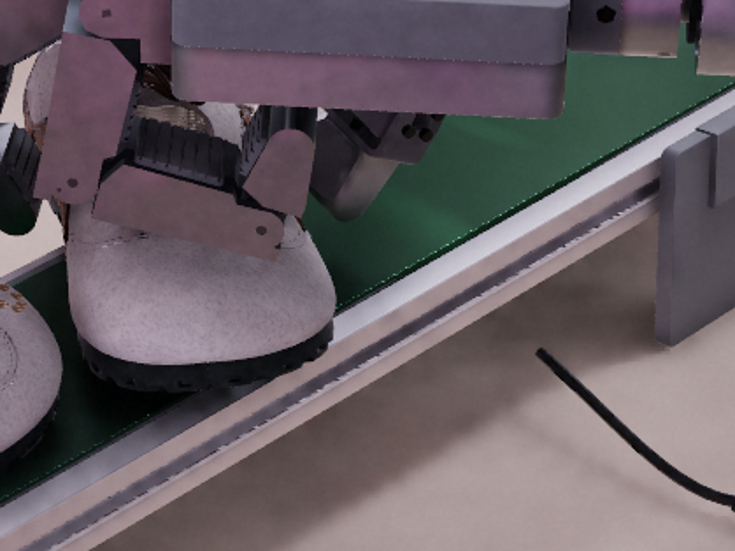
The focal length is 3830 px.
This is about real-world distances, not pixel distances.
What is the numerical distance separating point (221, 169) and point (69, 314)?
101 mm

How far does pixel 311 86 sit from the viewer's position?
98.6 cm

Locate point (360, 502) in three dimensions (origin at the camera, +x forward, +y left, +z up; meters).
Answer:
(1.140, 0.002, -0.068)

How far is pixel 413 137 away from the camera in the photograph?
1.111m

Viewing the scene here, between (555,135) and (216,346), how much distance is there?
209 mm

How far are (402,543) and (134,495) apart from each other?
0.109 meters

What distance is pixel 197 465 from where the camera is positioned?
105.3cm

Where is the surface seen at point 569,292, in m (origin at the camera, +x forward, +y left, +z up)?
(1.258, -0.066, -0.005)

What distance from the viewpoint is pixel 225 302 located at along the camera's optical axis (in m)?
1.035

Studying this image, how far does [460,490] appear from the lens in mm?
1146

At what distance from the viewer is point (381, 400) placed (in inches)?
47.04

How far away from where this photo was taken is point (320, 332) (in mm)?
1060

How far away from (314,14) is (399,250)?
6.78 inches

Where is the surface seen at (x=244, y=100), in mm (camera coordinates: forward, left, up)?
(989, 32, 45)

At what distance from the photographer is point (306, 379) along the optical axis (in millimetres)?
1081

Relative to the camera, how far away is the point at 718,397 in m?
1.196

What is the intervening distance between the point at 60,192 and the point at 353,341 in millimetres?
117
